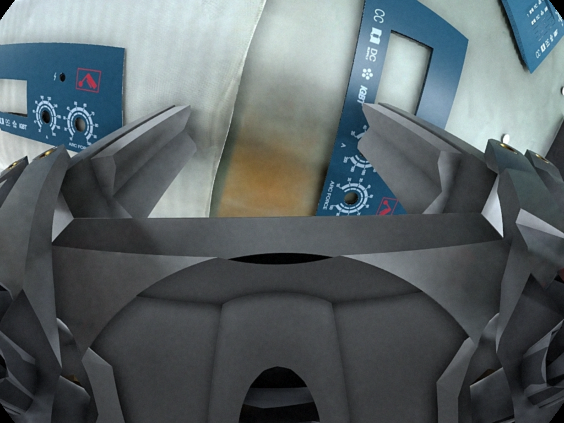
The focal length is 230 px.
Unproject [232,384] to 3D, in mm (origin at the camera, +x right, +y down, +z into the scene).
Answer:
(-4, 13, 14)

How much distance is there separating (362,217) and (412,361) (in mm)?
14

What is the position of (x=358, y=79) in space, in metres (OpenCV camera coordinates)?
(0.036, -0.061, 0.093)

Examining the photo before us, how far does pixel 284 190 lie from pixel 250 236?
11.5 centimetres

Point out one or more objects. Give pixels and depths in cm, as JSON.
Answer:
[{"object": "blue faceplate", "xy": [97, 82], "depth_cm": 7.7}]

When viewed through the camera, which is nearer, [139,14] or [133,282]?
[133,282]

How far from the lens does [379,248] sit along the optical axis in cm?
1.8

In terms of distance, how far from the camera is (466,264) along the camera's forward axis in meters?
0.015

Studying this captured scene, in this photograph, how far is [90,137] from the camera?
0.093m

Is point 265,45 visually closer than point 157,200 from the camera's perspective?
No

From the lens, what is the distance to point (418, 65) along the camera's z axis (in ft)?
0.295

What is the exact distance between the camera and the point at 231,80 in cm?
8.7

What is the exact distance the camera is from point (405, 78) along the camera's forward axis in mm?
95

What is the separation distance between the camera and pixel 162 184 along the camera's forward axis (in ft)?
0.219

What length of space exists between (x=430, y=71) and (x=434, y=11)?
0.036 meters

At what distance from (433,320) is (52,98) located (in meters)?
0.168

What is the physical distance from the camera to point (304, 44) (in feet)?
0.289
